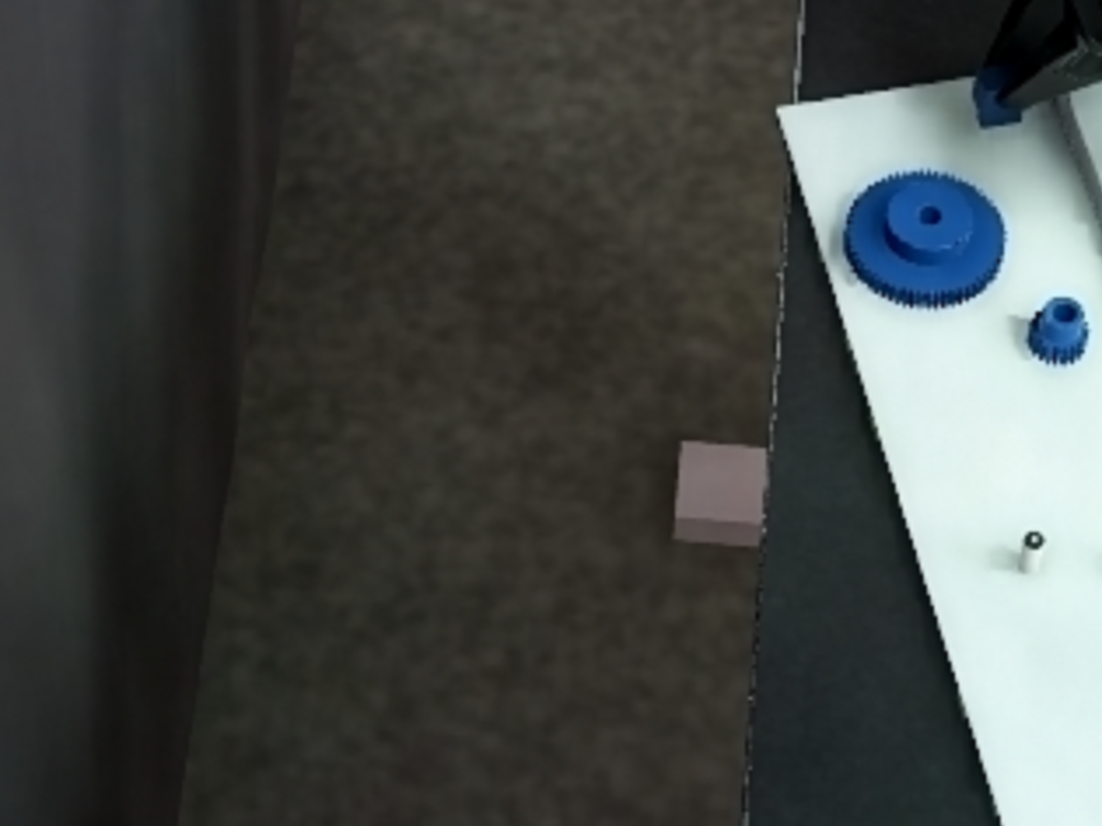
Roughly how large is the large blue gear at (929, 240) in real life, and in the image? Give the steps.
Physical span ≈ 6.2 cm
Edge pixels: (846, 224), (1003, 255)
Apparent span = sqrt((1003 - 846)^2 + (255 - 224)^2) = 160 px
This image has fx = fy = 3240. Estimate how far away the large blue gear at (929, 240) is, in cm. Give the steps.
Depth = focal length * physical span / apparent span = 3240 * 6.2 / 160 = 125.5 cm
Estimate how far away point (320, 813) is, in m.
2.123
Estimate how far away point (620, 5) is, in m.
2.501
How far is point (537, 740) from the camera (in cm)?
214.7
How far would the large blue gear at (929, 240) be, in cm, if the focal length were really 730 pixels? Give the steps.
Depth = focal length * physical span / apparent span = 730 * 6.2 / 160 = 28.3 cm
